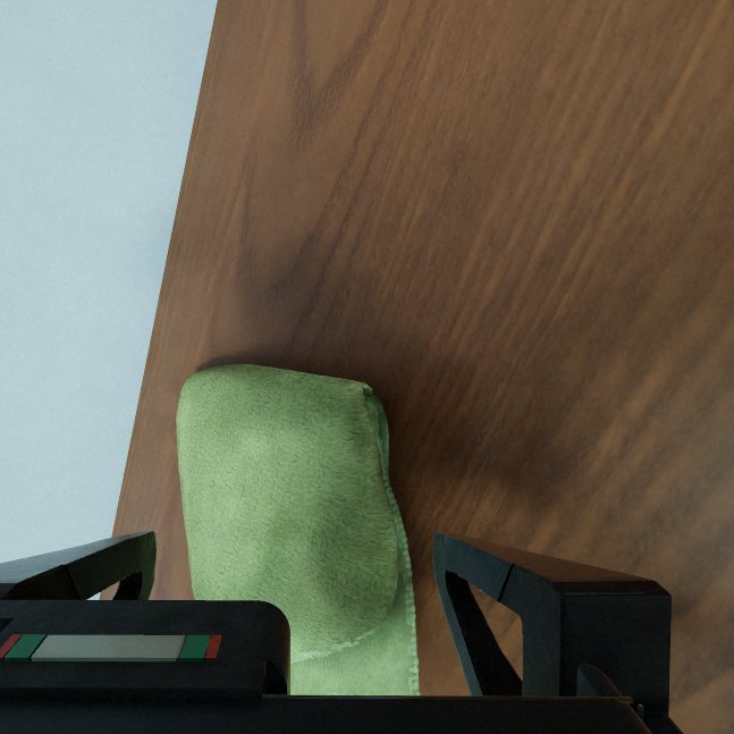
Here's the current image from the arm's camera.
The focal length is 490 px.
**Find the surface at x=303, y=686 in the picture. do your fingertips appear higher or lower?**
higher

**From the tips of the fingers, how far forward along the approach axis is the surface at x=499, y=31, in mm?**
39

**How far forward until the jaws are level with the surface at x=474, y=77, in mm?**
45

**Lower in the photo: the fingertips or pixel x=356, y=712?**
pixel x=356, y=712

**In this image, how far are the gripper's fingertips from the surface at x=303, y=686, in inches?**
4.6

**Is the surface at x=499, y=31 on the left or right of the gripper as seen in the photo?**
right

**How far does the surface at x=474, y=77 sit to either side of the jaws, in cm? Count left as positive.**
-7.3

